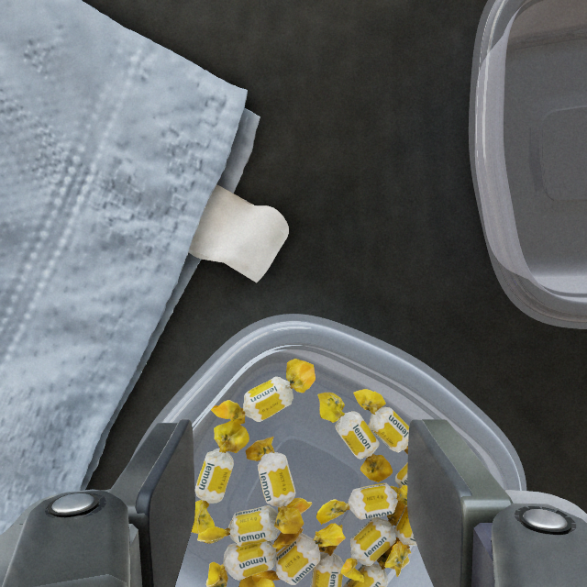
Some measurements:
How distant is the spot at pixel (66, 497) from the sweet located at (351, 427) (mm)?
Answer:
239 millimetres
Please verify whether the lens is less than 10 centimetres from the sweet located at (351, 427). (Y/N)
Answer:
N
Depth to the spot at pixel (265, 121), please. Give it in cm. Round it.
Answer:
30 centimetres
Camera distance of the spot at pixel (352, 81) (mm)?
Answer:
306 millimetres
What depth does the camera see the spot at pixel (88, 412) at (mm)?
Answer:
282 millimetres
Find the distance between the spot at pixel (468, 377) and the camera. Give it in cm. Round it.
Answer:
33 centimetres
